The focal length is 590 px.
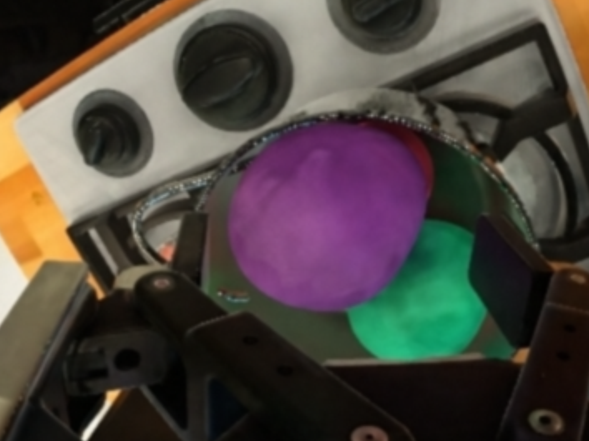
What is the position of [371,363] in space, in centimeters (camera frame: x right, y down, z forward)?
(1.3, 2.5, 9.9)

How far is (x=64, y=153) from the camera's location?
31.9 centimetres

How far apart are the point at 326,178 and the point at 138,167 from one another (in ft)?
0.558

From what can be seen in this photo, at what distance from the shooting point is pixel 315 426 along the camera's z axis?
7.4cm

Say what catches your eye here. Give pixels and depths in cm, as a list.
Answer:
- purple ball (345,212): 16.5 cm
- stove knob (233,69): 24.8 cm

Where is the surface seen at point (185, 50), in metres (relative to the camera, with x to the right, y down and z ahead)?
(-0.050, -0.079, 0.263)

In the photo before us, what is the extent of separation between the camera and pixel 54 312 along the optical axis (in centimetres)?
9.3

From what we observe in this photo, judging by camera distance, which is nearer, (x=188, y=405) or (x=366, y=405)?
(x=366, y=405)

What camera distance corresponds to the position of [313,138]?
175 mm

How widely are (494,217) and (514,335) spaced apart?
3.6 cm

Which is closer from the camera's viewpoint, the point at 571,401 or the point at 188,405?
the point at 571,401

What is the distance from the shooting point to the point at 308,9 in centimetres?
25.1

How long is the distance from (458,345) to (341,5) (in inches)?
5.86

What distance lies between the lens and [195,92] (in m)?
0.257

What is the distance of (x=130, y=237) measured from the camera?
0.315 metres

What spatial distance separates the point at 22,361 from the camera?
0.080 meters

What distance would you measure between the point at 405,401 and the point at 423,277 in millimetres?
114

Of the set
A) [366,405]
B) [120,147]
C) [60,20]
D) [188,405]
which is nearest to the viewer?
[366,405]
